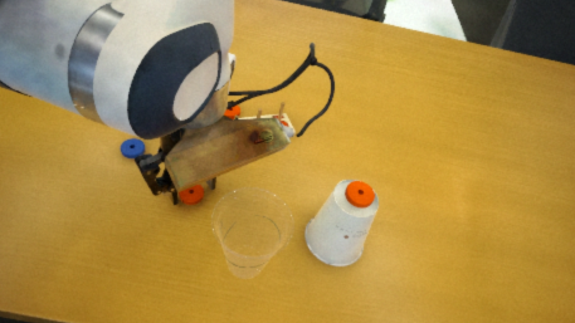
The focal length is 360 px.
[INFO] the blue ring @ (x=127, y=147) z distance from camera: 0.582 m
[INFO] dist the blue ring @ (x=127, y=147) to the orange ring @ (x=355, y=192): 0.369 m
[INFO] the white paper cup @ (x=350, y=225) depth value: 0.461 m
[INFO] the clear plastic cup @ (x=249, y=240) camera range: 0.510 m
